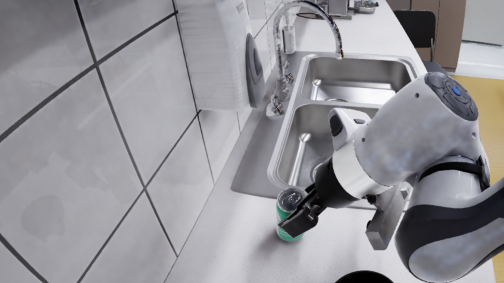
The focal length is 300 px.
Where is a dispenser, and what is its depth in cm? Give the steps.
Pixel: (252, 71)
Edge pixels: (248, 32), (259, 106)
Size in the image = sqrt((259 - 248)**2 + (106 - 32)**2) = 75 px
Real size ~ 14.2 cm
Distance from the camera = focal length * real size / size in the image = 300 * 14.2 / 75 = 56.8 cm
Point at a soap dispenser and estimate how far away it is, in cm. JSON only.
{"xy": [291, 48], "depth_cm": 124.8}
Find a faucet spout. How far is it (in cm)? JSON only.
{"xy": [328, 18], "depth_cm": 68.9}
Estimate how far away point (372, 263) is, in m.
0.453
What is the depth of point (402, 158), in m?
0.269
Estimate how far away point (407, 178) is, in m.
0.304
